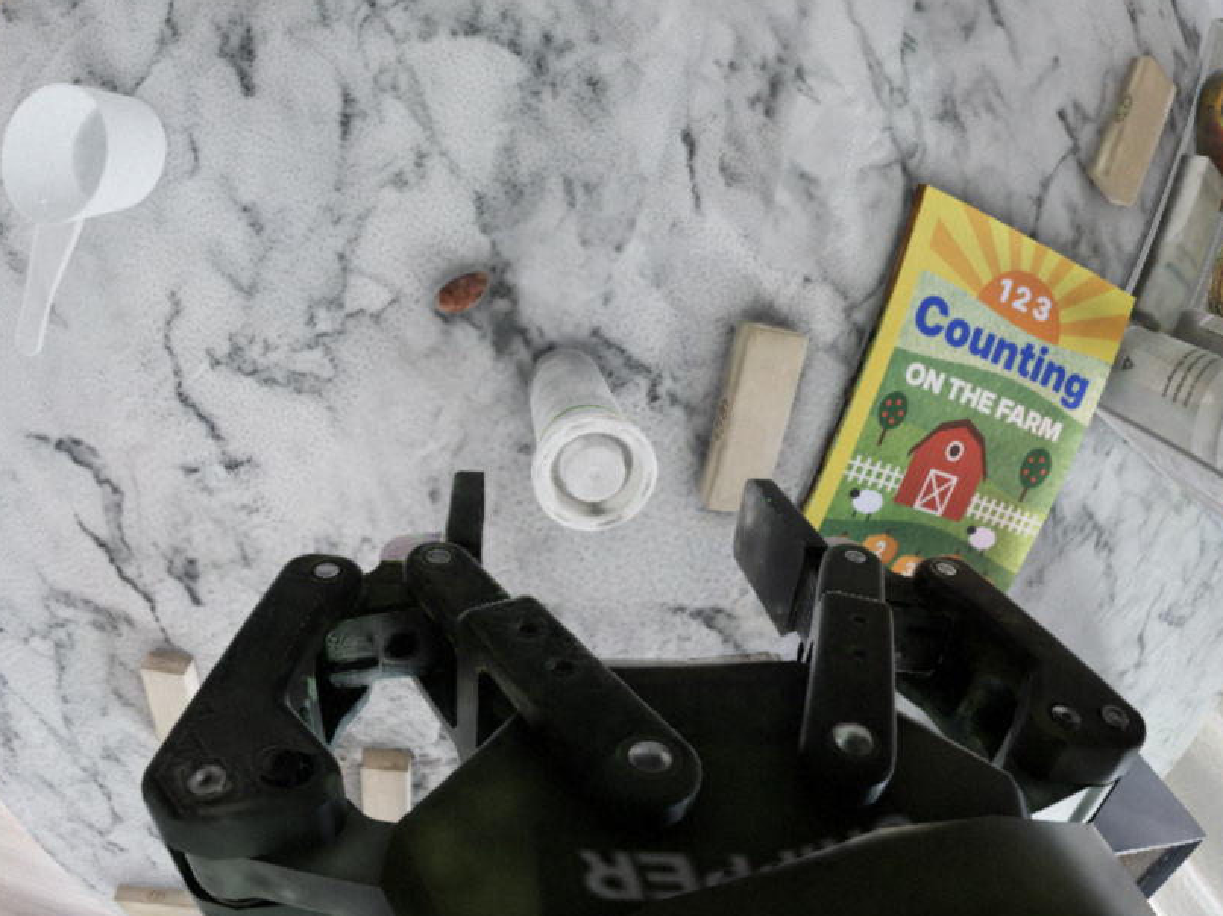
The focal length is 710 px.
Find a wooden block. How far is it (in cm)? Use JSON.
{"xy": [777, 348], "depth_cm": 25.1}
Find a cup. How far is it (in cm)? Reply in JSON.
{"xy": [120, 164], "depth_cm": 19.4}
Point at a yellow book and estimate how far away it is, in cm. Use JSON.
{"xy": [964, 467], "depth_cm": 27.8}
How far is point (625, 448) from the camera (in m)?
0.196
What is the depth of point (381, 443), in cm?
27.6
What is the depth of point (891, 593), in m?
0.120
